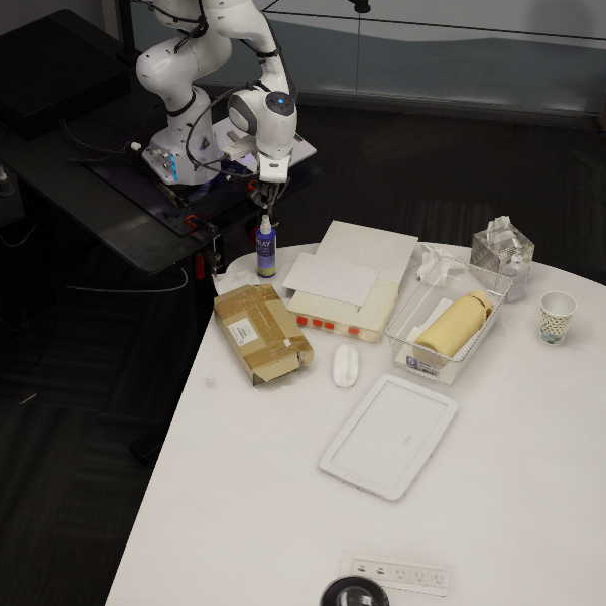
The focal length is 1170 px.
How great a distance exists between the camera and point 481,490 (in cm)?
254.4

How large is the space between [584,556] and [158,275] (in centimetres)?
213.3

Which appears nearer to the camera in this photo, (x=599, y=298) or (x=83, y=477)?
(x=599, y=298)

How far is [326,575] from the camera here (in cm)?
238.4

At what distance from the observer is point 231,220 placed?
300.9 centimetres

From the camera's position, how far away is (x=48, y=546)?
3300 mm

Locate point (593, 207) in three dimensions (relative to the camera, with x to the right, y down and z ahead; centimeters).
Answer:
(110.2, -36.3, 444.4)

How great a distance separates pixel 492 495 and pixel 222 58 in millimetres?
1226

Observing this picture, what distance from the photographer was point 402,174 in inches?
180.67

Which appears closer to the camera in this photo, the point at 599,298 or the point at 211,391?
the point at 211,391

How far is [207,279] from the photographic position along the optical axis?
10.631 feet

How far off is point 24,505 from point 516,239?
160.3 cm

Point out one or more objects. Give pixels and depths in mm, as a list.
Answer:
- white flat panel (378, 452): 2611 mm
- paper cup (563, 313): 2875 mm
- white paper sheet (345, 283): 2970 mm
- brown cardboard box (252, 323): 2843 mm
- clear plastic bin (430, 303): 2942 mm

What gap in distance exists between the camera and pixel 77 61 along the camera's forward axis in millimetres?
3397

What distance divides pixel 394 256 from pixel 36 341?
1.439 m

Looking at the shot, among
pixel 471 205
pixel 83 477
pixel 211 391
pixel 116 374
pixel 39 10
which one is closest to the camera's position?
pixel 211 391

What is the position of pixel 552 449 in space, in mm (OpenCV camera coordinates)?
(559, 328, 2631)

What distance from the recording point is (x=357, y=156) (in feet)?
15.343
